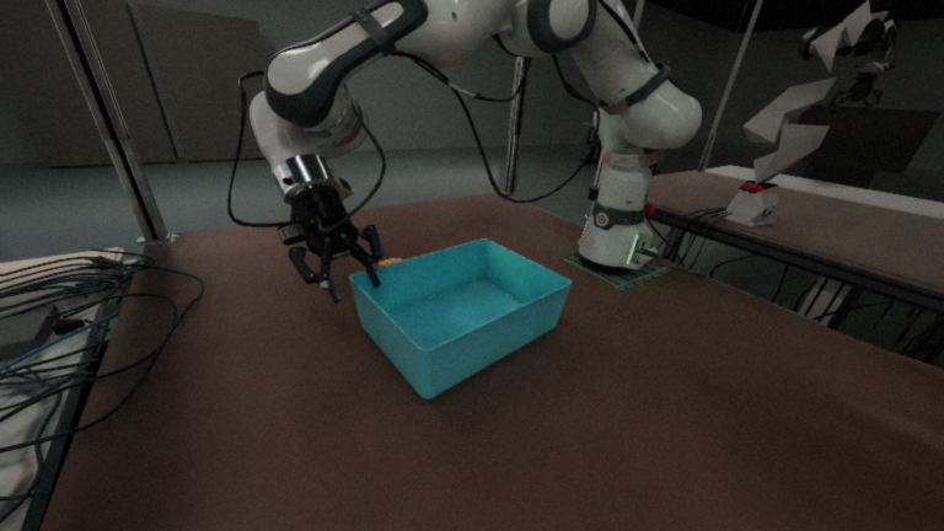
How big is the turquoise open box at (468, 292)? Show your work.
Actual size ≈ 33.4 cm
Edge pixels: (377, 345), (528, 258)
Apparent size = √((528 - 377)² + (345 - 258)²) = 174 px
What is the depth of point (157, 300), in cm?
65.5
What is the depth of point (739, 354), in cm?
61.8
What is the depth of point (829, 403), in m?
0.525
